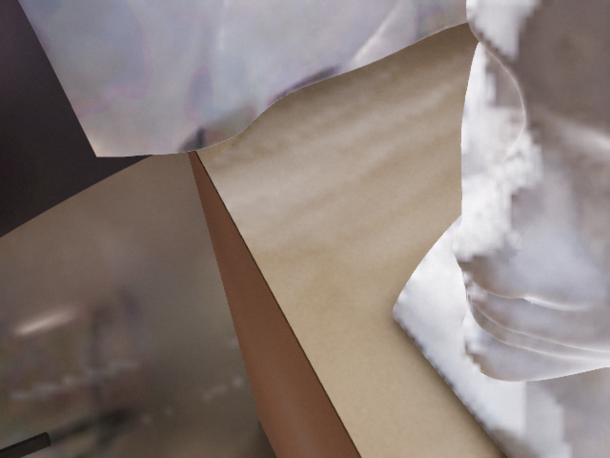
Of the surface at (443, 315) and the surface at (467, 237), the lower depth value goes to the surface at (467, 237).
Of the surface at (506, 150) and the surface at (582, 8), the lower depth value goes to the surface at (582, 8).
Of the surface at (537, 67) and the surface at (599, 311), the lower depth value goes to the surface at (537, 67).
The range from the camera to the surface at (498, 240) is 15.3 centimeters.
